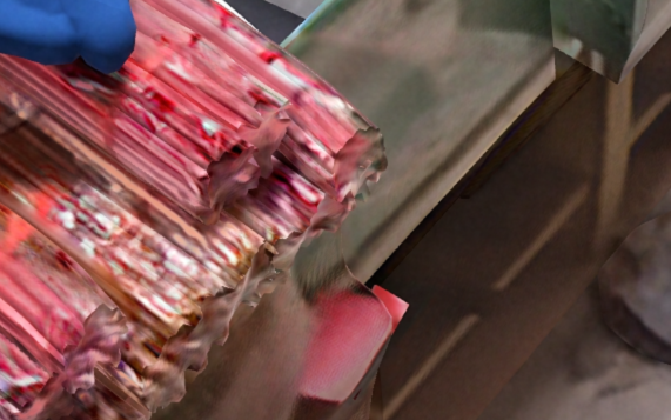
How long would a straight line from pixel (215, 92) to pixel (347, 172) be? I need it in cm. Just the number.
9.3
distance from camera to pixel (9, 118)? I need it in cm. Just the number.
114.9
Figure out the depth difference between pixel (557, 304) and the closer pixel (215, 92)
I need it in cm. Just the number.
85.9
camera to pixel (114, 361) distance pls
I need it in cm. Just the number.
107.3
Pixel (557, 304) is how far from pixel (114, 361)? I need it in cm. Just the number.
93.8
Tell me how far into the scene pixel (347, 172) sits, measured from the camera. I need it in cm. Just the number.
114.0
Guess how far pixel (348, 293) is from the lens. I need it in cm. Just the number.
142.9
